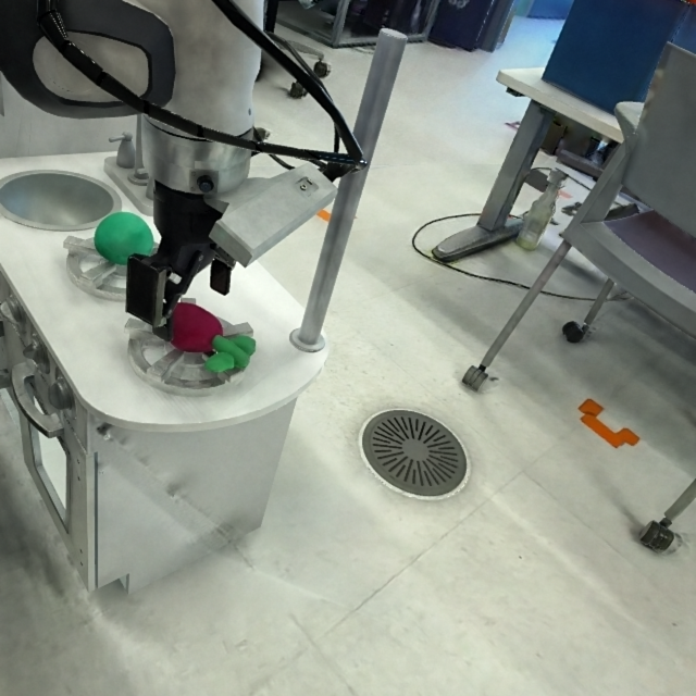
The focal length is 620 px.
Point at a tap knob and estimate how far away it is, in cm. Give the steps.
Position in the image: (123, 161)
Endpoints: (120, 135), (130, 168)
Apparent span = √((130 - 120)² + (168 - 135)²) = 34 px
Physical span ≈ 4.9 cm
Depth = focal length · physical span / apparent span = 620 · 4.9 / 34 = 89.4 cm
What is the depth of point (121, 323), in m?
0.70
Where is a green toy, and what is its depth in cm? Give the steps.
Position in the image: (133, 234)
Endpoints: (95, 249), (149, 226)
Apparent span = √((149 - 95)² + (249 - 226)²) = 59 px
Physical span ≈ 6.7 cm
Depth = focal length · physical span / apparent span = 620 · 6.7 / 59 = 70.4 cm
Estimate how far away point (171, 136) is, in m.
0.46
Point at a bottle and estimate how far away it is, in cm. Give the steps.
Position in the image: (531, 224)
Endpoints: (523, 247), (562, 170)
Apparent span = √((562 - 523)² + (247 - 170)²) = 86 px
Physical span ≈ 28.3 cm
Depth = focal length · physical span / apparent span = 620 · 28.3 / 86 = 204.0 cm
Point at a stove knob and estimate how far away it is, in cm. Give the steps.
Position in the image: (61, 396)
Endpoints: (53, 380), (63, 408)
Apparent span = √((63 - 53)² + (408 - 380)²) = 30 px
Physical span ≈ 3.2 cm
Depth = focal length · physical span / apparent span = 620 · 3.2 / 30 = 66.1 cm
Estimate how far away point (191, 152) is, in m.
0.47
